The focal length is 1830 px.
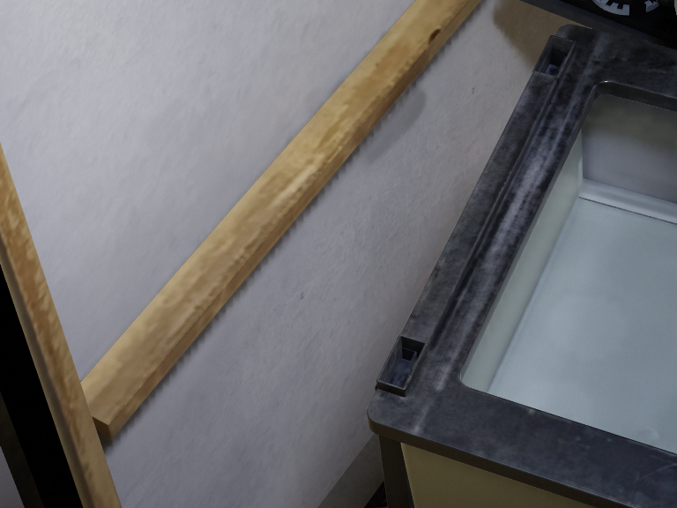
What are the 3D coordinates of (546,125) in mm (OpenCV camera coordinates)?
(150, -92, 1318)

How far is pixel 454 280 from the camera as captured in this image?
1229mm

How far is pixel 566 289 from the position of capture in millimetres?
1437

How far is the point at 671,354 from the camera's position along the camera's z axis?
54.77 inches

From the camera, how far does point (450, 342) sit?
3.963 feet

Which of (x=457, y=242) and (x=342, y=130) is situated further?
(x=342, y=130)

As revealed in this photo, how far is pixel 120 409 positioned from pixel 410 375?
34.4cm

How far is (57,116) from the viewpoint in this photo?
4.214 feet

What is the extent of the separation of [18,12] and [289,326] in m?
0.636

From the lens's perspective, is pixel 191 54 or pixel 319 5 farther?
pixel 319 5

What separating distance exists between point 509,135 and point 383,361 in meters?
0.746

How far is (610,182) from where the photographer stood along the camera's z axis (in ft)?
4.896

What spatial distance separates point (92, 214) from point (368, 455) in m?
0.772

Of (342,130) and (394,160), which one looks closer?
(342,130)

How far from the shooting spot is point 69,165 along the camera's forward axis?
1.322 metres

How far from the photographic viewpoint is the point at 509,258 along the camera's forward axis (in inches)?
49.10

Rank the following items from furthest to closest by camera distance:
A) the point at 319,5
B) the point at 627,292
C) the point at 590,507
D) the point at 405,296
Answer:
the point at 405,296 > the point at 319,5 > the point at 627,292 > the point at 590,507

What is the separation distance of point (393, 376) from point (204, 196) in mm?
357

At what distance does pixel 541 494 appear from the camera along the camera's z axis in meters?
1.179

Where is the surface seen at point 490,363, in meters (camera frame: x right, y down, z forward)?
(0.114, 0.082, 1.372)

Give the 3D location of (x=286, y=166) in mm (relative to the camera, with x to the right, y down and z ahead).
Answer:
(-45, -76, 1589)

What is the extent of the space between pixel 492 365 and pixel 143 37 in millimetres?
356

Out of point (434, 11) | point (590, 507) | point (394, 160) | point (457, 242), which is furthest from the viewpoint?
point (394, 160)
